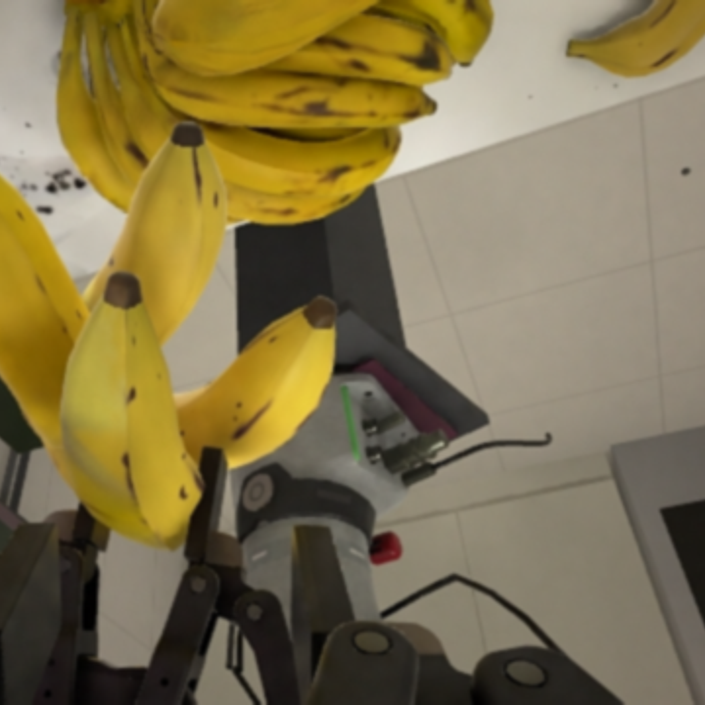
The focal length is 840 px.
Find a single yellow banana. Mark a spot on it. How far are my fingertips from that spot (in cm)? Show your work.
Where the fingertips would meet: pixel (176, 568), depth ≈ 15.8 cm
Single yellow banana: pixel (658, 47), depth ≈ 52.0 cm
Forward = object depth - fingertip depth = 52.0 - 15.8 = 36.2 cm
Right of the fingertips ≈ 27.6 cm
Down from the fingertips ≈ -22.9 cm
Straight-line distance = sqrt(forward^2 + right^2 + down^2) = sqrt(36.2^2 + 27.6^2 + (-22.9)^2) = 51.0 cm
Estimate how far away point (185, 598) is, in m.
0.259
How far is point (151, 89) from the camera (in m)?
0.459
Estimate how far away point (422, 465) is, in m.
0.808
